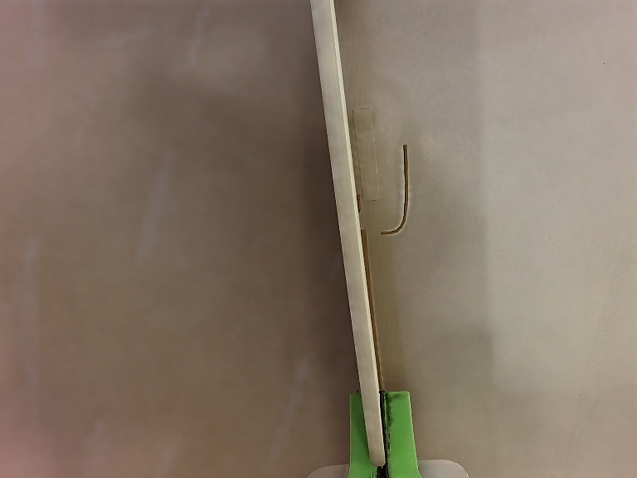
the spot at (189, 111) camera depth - 176 millimetres
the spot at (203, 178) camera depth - 183 millimetres
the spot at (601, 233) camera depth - 148 millimetres
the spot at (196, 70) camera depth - 173 millimetres
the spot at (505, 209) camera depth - 147 millimetres
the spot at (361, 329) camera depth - 113 millimetres
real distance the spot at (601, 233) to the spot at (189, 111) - 135 millimetres
